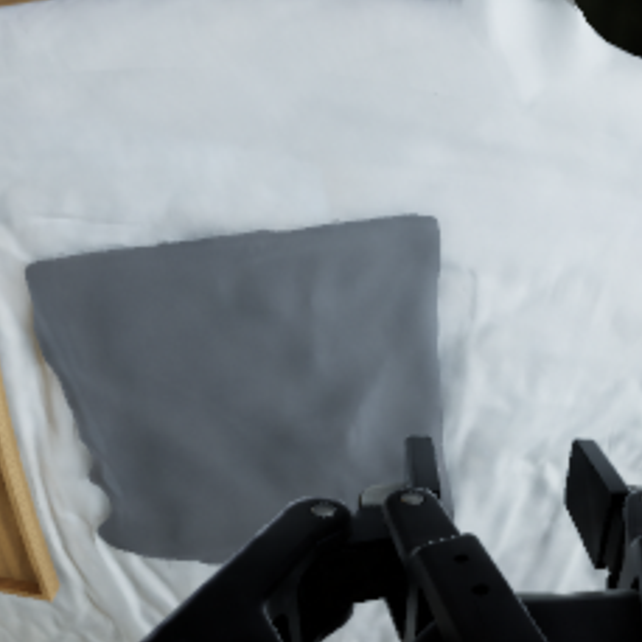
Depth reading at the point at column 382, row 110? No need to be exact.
I'd say 37 centimetres.
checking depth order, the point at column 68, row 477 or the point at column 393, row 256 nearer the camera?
The point at column 393, row 256 sits closer.
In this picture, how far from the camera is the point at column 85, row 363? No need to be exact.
Roughly 44 centimetres from the viewpoint.
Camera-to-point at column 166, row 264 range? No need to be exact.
Somewhere near 41 centimetres.
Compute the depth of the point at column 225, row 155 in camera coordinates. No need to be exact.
Close to 39 centimetres.
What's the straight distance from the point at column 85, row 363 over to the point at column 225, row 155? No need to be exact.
Roughly 20 centimetres in a straight line.
